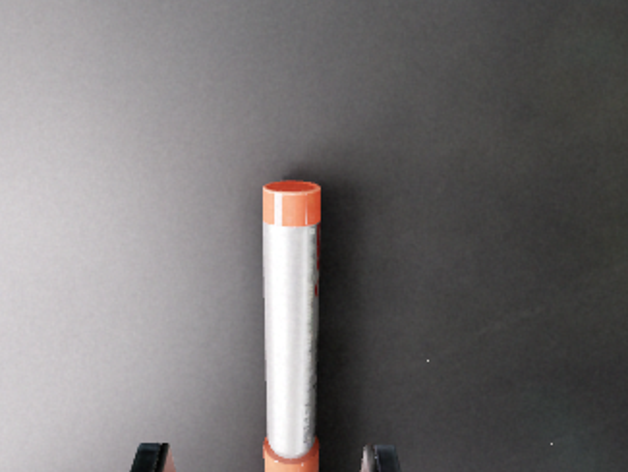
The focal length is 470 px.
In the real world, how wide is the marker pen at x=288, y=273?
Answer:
around 1.6 cm
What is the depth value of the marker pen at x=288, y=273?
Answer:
around 13.2 cm
